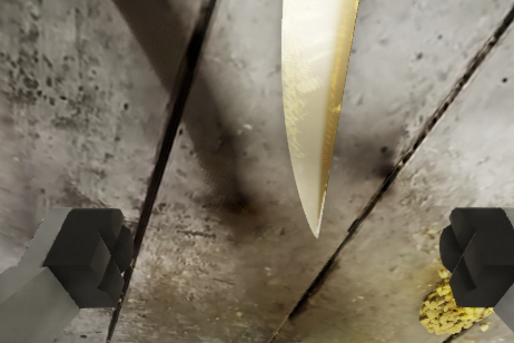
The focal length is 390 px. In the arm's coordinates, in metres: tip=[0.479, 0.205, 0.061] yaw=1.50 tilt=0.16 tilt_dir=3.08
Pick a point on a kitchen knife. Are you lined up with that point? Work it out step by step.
Kitchen knife: pixel (319, 30)
Where the gripper would land: (286, 120)
Offset right in the picture ≈ 0.010 m
Offset up in the picture ≈ 0.032 m
Picture right, in the arm's axes = (cos(yaw), sin(yaw)) = (cos(1.50), sin(1.50)) = (0.071, 0.997)
Picture up, in the arm's axes = (-sin(yaw), cos(yaw)) = (-0.997, 0.071)
Move = offset right × picture right + offset up × picture up = 0.010 × (0.071, 0.997) + 0.032 × (-0.997, 0.071) = (-0.031, 0.012) m
Goal = tip + move = (0.479, 0.205) + (-0.031, 0.012) = (0.448, 0.217) m
Distance to move = √((-0.031)² + 0.012²) = 0.033 m
Lined up (within 0.02 m)? 0.033 ≥ 0.02, so no
